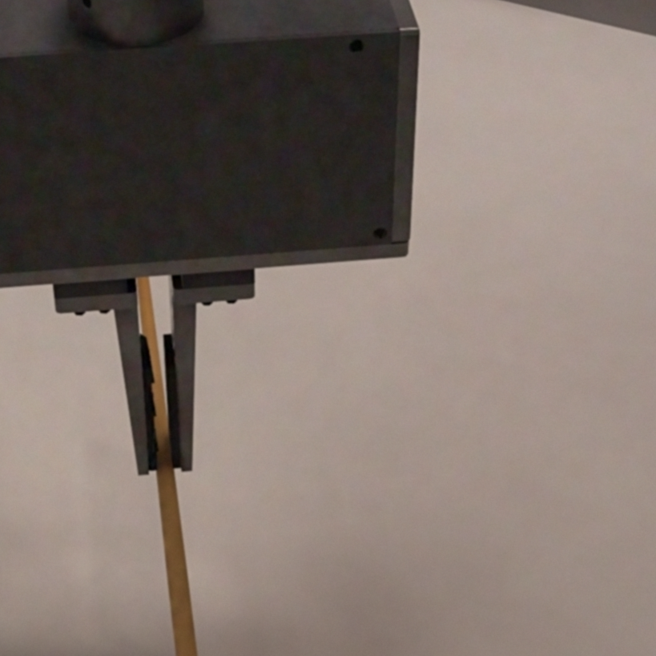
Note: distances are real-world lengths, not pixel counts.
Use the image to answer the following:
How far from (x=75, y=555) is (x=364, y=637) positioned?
0.122 meters

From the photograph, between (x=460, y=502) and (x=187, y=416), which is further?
(x=460, y=502)

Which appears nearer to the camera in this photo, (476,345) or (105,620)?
(105,620)

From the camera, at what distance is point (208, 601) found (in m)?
0.718

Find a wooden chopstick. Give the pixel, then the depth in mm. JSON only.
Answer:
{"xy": [186, 646], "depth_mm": 600}

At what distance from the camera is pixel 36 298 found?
87.1 cm

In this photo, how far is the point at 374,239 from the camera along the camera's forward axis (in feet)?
1.983

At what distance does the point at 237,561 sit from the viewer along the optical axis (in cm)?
73.4

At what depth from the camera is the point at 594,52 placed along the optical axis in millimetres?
1033

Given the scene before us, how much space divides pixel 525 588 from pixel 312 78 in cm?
24.5

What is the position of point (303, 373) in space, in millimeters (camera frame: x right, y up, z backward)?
(-10, -20, -824)

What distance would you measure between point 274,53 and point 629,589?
10.78 inches

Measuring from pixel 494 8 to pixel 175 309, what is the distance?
0.503 m

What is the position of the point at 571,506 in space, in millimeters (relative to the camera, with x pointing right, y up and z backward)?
(97, -71, -754)

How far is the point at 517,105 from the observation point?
99.3 centimetres

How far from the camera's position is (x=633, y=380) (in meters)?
0.815

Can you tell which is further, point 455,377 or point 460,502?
point 455,377

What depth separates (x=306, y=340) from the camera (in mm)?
842
